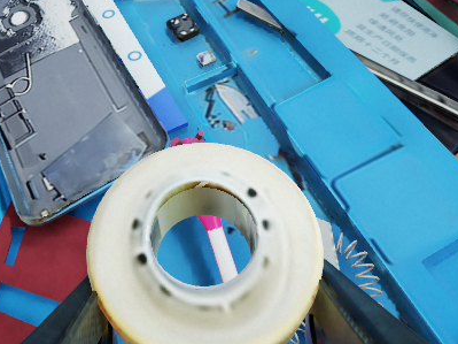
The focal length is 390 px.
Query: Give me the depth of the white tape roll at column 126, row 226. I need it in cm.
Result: Around 9.1 centimeters
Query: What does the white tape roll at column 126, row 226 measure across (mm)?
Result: Around 52 millimeters
